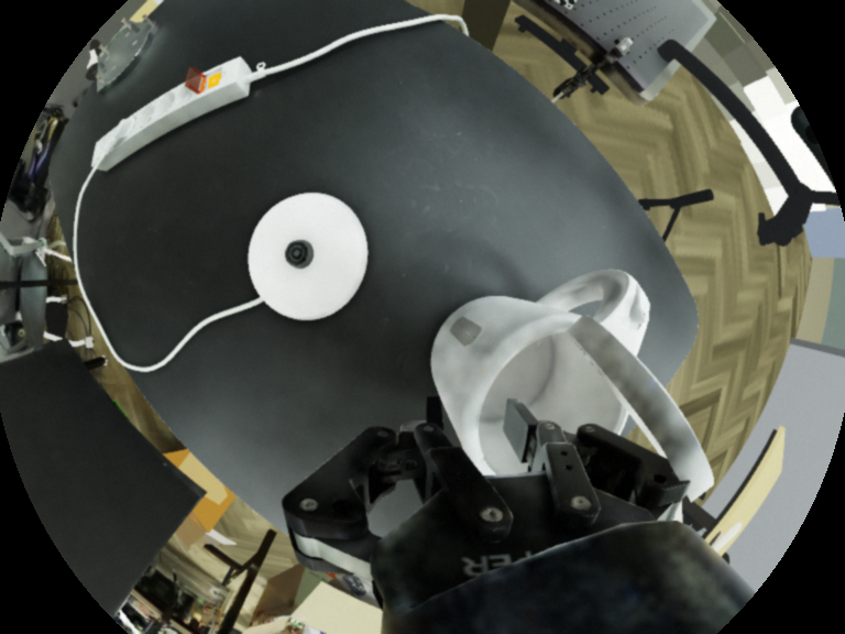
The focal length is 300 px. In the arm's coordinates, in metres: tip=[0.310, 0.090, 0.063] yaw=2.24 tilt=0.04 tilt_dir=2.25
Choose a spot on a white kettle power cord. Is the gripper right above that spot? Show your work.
White kettle power cord: pixel (254, 303)
Where the gripper would land: (446, 357)
Gap right in the image ≈ -0.210 m
Gap up in the image ≈ 0.045 m
Image right, in the arm's axes = (cos(yaw), sin(yaw)) = (cos(2.24), sin(2.24)) = (-0.620, 0.784)
Image up, in the arm's axes = (-sin(yaw), cos(yaw)) = (-0.784, -0.620)
Move = gap right · image right + gap up · image up = -0.210 · (-0.620, 0.784) + 0.045 · (-0.784, -0.620) = (0.095, -0.193) m
Target = tip + move = (0.310, 0.090) + (0.095, -0.193) = (0.405, -0.103) m
Length of the move = √(0.095² + (-0.193)²) = 0.215 m
Lined up (within 0.02 m)? 0.215 ≥ 0.02, so no
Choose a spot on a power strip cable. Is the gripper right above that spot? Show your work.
Power strip cable: pixel (267, 72)
Where the gripper would land: (446, 357)
Gap right in the image ≈ -0.229 m
Gap up in the image ≈ 0.334 m
Image right, in the arm's axes = (cos(yaw), sin(yaw)) = (cos(2.24), sin(2.24)) = (-0.620, 0.784)
Image up, in the arm's axes = (-sin(yaw), cos(yaw)) = (-0.784, -0.620)
Move = gap right · image right + gap up · image up = -0.229 · (-0.620, 0.784) + 0.334 · (-0.784, -0.620) = (-0.120, -0.387) m
Target = tip + move = (0.310, 0.090) + (-0.120, -0.387) = (0.190, -0.297) m
Length of the move = √((-0.120)² + (-0.387)²) = 0.405 m
Lined up (within 0.02 m)? 0.405 ≥ 0.02, so no
